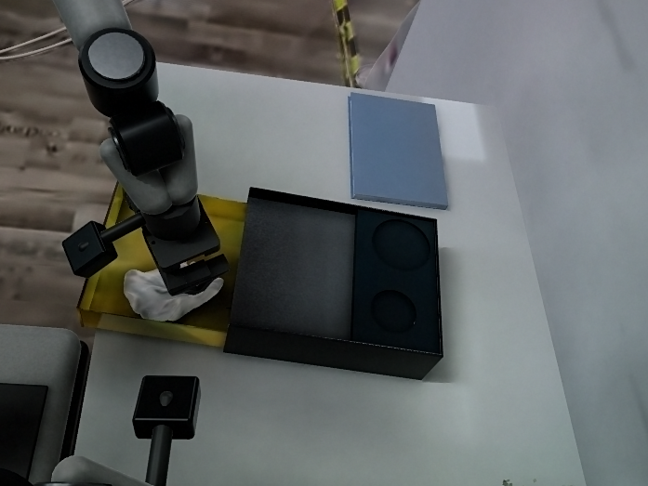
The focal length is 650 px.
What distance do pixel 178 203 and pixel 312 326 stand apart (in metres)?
0.24

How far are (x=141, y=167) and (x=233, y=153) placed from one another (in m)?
0.39

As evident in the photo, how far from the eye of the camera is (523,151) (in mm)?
1025

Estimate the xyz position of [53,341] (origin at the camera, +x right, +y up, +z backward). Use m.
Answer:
(-0.552, -0.201, -1.315)

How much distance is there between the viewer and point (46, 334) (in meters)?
1.32

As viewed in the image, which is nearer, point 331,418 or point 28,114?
point 331,418

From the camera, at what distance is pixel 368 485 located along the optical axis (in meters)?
0.74

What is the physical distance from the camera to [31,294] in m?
1.56

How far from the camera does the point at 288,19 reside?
2.30 metres

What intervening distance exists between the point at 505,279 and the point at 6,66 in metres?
1.67

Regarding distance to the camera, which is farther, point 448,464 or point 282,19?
point 282,19

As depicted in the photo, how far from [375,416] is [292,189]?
0.35 meters

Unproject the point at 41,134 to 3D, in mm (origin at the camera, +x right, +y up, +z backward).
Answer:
(-800, 308, -1817)

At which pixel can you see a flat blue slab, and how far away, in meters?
[405, 172], 0.994 meters

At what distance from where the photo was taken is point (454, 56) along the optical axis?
1.35 metres

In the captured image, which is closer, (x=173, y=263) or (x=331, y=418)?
(x=173, y=263)

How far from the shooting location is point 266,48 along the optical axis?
7.195 feet

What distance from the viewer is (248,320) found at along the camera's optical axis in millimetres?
753
